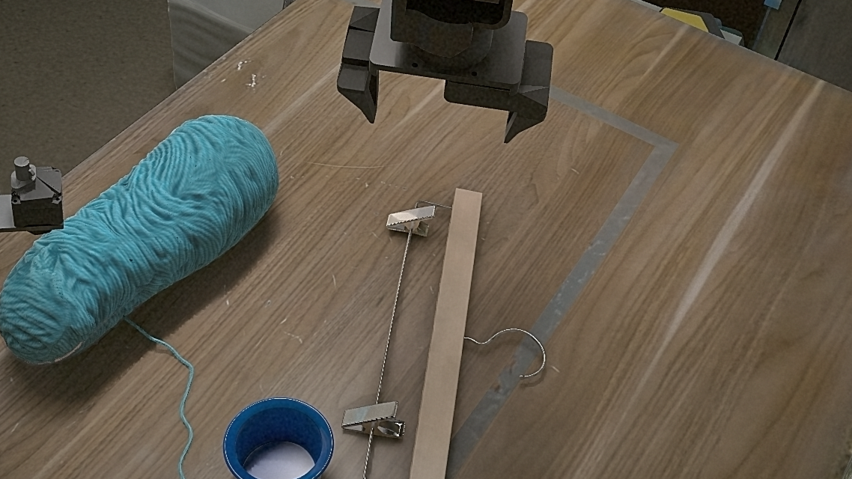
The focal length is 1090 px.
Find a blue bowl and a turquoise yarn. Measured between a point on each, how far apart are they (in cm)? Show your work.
Blue bowl: pixel (275, 457), depth ≈ 85.1 cm
Turquoise yarn: pixel (50, 295), depth ≈ 82.5 cm
Gap across the image ≈ 21.1 cm
Depth gap = 85.1 - 82.5 = 2.6 cm
Distance = √(gap across the image² + depth gap²) = √(21.1² + 2.6²) = 21.3 cm
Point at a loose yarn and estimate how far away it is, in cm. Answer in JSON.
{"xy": [189, 366], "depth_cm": 90.2}
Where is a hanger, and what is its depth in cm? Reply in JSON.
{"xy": [445, 379], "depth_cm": 90.1}
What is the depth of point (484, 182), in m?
1.090
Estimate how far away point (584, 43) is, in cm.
126.8
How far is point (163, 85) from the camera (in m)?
2.470
